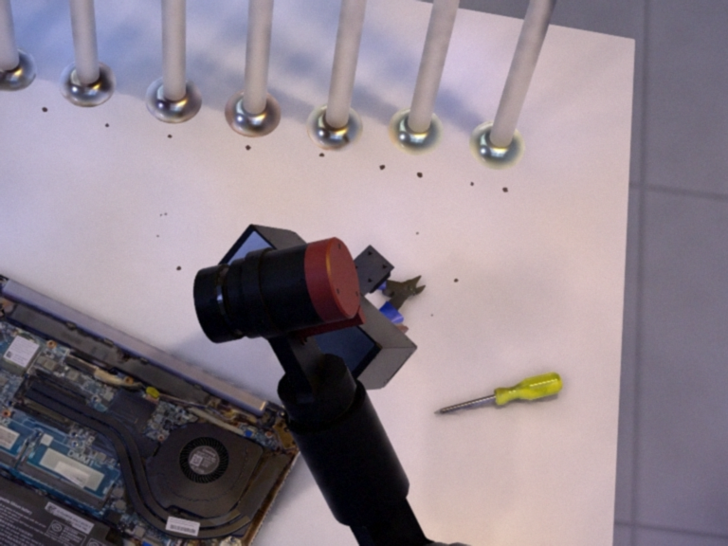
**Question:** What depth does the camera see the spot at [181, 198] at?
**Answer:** approx. 1.49 m

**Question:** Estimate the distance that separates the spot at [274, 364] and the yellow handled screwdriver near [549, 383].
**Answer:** approx. 0.23 m

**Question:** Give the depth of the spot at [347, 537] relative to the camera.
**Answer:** approx. 1.35 m

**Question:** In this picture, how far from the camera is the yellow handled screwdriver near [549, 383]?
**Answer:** approx. 1.41 m

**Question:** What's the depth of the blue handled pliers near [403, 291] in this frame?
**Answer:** approx. 1.46 m

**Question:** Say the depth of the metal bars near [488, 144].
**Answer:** approx. 1.53 m

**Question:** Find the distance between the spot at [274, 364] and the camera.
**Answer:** approx. 1.42 m

